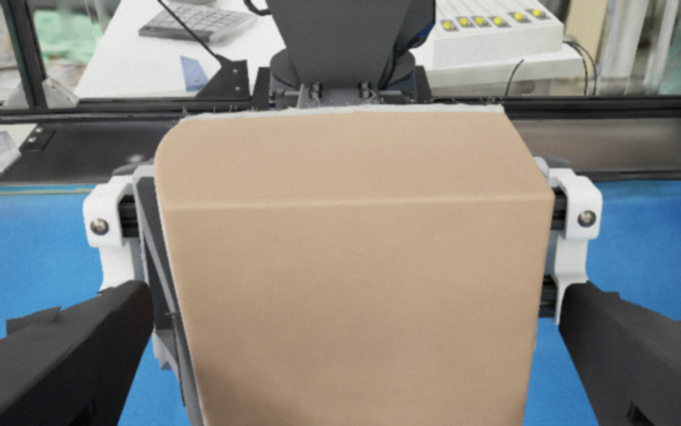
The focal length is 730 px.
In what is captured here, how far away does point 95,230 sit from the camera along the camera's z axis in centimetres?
20.7

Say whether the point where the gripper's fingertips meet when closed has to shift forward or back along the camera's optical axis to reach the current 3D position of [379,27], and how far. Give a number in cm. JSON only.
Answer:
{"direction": "forward", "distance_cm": 11.8}

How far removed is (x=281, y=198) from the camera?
10.4cm

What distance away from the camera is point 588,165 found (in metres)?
0.69

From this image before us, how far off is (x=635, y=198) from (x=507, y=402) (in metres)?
0.55

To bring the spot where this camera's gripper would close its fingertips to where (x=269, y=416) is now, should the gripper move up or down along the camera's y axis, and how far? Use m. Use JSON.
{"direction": "down", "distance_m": 0.020}

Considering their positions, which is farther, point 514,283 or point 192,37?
point 192,37

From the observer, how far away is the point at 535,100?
77.1 cm

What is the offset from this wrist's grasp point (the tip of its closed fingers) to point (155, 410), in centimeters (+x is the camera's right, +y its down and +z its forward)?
(-11.5, 10.4, 31.1)

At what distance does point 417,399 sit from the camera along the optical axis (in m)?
0.12

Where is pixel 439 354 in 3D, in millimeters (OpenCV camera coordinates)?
(16, 23, 119)

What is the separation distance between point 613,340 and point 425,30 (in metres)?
0.26

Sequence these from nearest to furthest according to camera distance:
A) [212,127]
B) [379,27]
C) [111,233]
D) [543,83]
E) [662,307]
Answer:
[212,127] < [111,233] < [379,27] < [662,307] < [543,83]

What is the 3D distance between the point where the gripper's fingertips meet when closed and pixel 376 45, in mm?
140

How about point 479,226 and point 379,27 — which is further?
point 379,27

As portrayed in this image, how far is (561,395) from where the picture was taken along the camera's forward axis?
0.45 meters

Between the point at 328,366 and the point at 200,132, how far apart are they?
4.6 cm

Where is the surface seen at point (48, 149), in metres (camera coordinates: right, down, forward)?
(-0.292, -0.063, 0.726)

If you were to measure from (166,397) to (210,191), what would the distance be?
37.2 centimetres

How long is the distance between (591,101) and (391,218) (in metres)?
0.72

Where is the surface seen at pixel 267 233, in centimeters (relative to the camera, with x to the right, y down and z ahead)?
(-1.1, 0.3, 10.6)

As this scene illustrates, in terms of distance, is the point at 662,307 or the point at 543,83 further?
the point at 543,83

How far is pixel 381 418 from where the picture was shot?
12.7cm

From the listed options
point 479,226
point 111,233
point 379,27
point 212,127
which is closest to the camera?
point 479,226

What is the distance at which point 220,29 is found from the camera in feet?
3.41

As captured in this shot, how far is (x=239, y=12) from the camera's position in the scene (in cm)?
111.4
